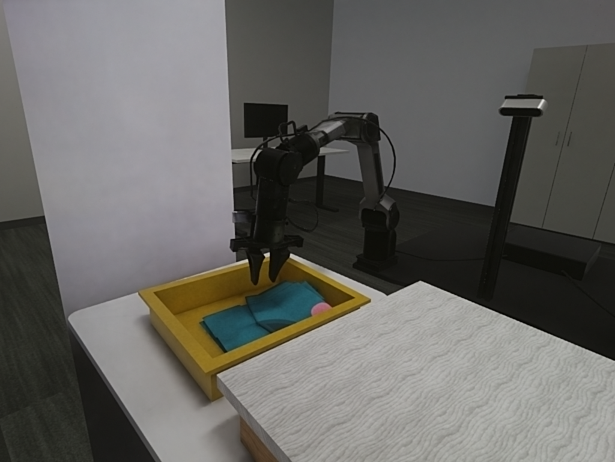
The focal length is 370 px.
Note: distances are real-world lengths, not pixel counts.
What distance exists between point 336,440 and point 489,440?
16.1 cm

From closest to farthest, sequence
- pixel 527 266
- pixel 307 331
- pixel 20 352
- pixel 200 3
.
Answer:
pixel 307 331
pixel 200 3
pixel 527 266
pixel 20 352

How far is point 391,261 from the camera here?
1.036 meters

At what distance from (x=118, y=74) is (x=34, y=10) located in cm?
15.4

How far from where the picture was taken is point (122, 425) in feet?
3.021

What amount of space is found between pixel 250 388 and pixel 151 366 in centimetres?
27.6

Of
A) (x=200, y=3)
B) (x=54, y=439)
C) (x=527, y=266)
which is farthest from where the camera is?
(x=54, y=439)

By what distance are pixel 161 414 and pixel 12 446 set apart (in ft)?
4.094

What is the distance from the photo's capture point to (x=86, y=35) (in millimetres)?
686

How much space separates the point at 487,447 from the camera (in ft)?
1.226

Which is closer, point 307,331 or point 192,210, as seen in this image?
point 307,331

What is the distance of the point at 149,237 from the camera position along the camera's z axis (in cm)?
85.9

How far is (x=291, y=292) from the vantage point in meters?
0.810

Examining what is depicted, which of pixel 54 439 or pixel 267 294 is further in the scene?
pixel 54 439

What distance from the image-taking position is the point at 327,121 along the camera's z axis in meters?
0.753

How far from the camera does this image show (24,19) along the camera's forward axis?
0.620 m

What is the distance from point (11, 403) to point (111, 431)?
948 millimetres

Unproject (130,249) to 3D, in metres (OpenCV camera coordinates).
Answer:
(-0.403, 0.042, 0.835)

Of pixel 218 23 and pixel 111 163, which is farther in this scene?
pixel 218 23

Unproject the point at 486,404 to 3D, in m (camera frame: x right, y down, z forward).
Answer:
(0.210, 0.203, 0.429)

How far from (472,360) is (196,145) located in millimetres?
737

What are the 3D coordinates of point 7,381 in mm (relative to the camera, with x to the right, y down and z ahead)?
(-1312, 658, 1603)

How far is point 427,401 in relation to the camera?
0.430 meters
